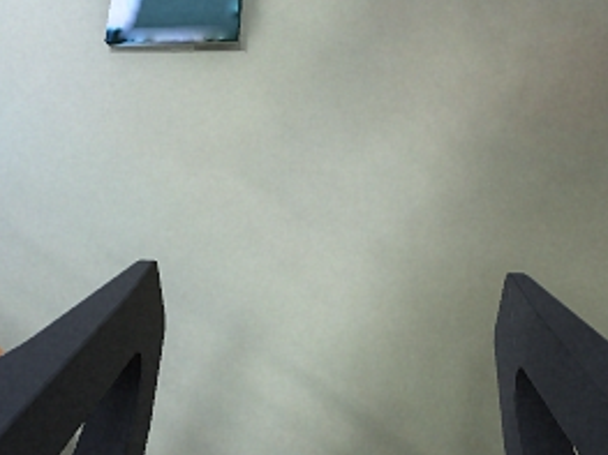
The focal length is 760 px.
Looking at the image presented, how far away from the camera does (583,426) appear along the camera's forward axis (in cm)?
8.2

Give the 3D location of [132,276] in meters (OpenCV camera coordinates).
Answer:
(-0.025, 0.007, 0.108)

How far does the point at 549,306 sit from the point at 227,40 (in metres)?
0.117

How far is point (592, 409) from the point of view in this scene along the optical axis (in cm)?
7.9

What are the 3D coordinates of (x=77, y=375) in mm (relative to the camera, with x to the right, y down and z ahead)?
(-25, 17, 85)

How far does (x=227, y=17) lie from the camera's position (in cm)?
18.6

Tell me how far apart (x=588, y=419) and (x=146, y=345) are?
0.205 ft

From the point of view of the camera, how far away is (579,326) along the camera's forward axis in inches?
3.68

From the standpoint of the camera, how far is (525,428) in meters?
0.105

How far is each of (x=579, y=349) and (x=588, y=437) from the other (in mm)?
11

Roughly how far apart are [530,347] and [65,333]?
0.059 m

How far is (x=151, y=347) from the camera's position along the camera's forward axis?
0.115m

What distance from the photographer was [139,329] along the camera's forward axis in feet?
0.354

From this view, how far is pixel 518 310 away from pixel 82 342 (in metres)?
0.059

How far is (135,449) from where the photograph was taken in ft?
0.357

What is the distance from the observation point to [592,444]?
79mm

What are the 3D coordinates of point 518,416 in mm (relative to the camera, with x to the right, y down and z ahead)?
(30, 27, 106)
